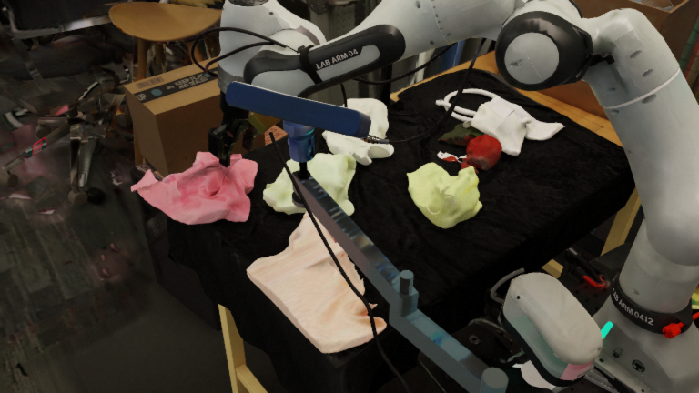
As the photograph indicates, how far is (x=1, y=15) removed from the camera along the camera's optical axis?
2.223 meters

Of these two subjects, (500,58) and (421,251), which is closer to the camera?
(500,58)

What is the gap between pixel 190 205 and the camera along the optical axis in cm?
129.4

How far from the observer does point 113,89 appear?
2635 millimetres

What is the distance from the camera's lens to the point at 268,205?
1.344 m

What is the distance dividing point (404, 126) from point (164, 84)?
30.01 inches

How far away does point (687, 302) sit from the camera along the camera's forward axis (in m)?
1.005

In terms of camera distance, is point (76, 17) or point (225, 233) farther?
point (76, 17)

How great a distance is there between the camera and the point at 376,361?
3.693 feet

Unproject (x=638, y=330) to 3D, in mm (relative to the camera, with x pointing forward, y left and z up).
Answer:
(1028, -471, -219)

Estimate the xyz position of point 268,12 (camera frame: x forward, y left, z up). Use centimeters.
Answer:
(99.3, 12.7, 29.0)

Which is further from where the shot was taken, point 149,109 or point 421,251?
point 149,109

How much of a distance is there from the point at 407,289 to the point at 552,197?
85.7cm

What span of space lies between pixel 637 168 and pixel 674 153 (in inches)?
2.23

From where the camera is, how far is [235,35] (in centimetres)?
100.7

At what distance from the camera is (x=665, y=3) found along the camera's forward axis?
1.522m

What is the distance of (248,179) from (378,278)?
749 mm
